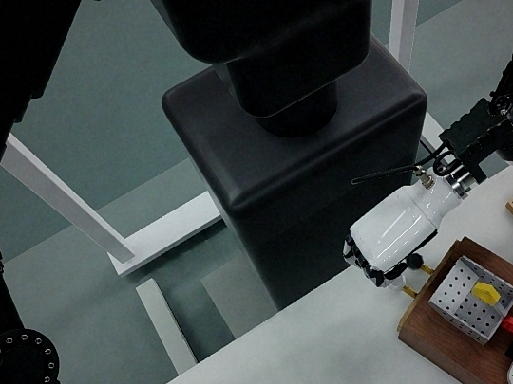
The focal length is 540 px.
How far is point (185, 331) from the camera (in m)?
1.68
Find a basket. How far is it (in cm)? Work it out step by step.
Location: (481, 290)
Edges: (464, 333), (501, 278)
Size in the image = √((501 − 464)² + (333 − 278)²) = 66 px
Physical size ≈ 7.9 cm
Distance from the camera = focal length × physical size / size in the image = 540 × 7.9 / 66 = 64.6 cm
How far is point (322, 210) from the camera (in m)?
1.03
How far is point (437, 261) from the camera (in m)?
0.79
